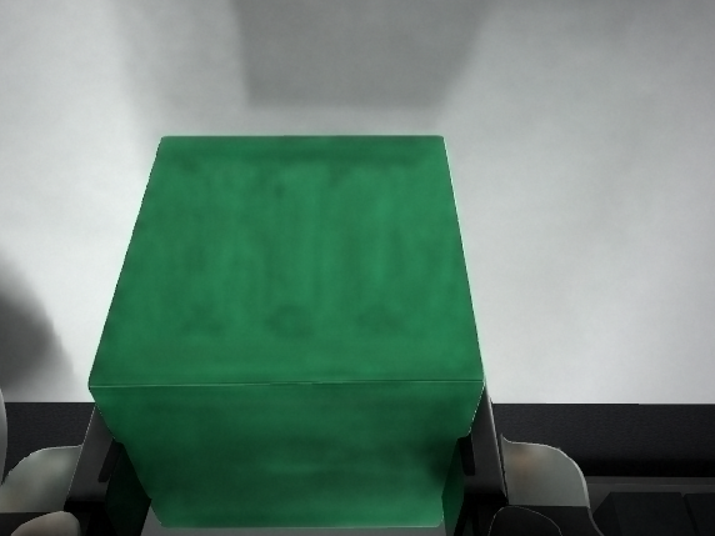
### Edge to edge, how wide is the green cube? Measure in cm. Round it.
5 centimeters.

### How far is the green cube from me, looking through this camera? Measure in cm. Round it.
9 centimeters.

